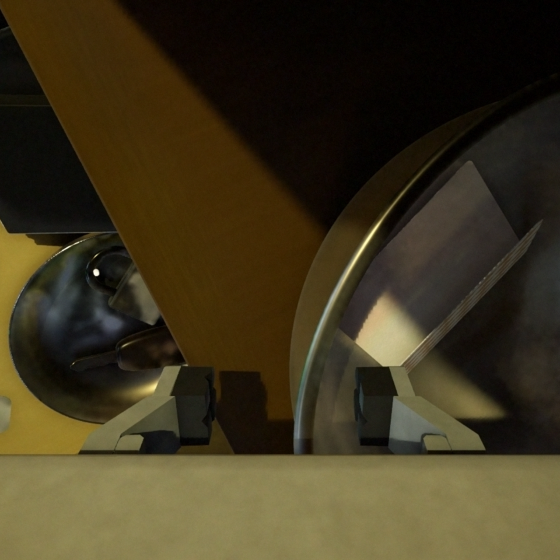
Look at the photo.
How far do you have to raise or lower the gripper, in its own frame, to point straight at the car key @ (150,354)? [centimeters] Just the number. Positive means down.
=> 7.7
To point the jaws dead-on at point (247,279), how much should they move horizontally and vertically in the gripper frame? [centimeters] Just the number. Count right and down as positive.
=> -1.6, -1.3
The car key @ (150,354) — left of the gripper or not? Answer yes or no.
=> yes
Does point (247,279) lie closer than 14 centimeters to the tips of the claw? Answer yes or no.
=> yes
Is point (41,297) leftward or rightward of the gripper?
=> left
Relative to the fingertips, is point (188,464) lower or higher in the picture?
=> lower
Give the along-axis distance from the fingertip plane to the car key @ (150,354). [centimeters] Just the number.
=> 13.7
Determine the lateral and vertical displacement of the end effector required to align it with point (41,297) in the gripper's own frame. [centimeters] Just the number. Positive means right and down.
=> -14.1, 3.1
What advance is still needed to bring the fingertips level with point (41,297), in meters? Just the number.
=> 0.126
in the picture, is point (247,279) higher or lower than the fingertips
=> higher
